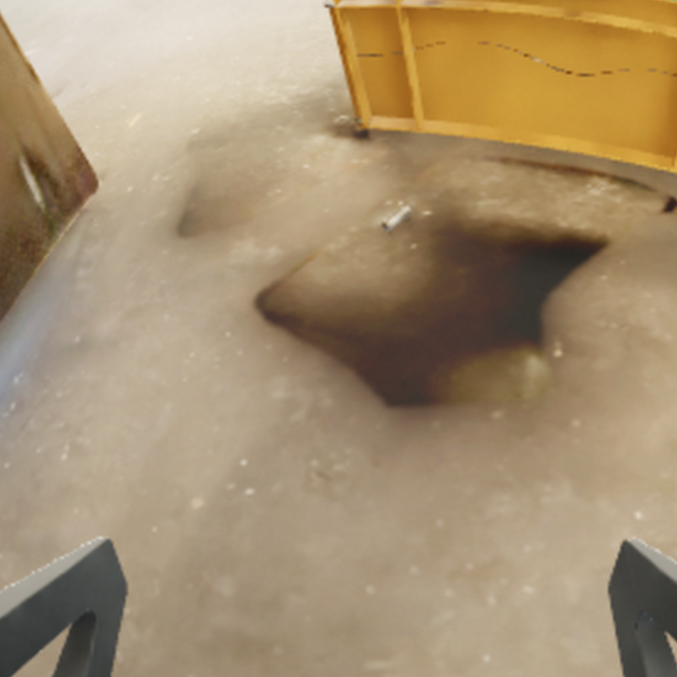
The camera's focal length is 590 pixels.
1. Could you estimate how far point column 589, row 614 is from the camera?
295 millimeters.
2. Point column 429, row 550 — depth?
340 millimeters.
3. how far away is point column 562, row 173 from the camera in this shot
497 millimeters.
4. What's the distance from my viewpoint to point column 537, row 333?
409 millimeters.
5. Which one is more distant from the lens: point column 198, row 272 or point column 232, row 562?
Point column 198, row 272.
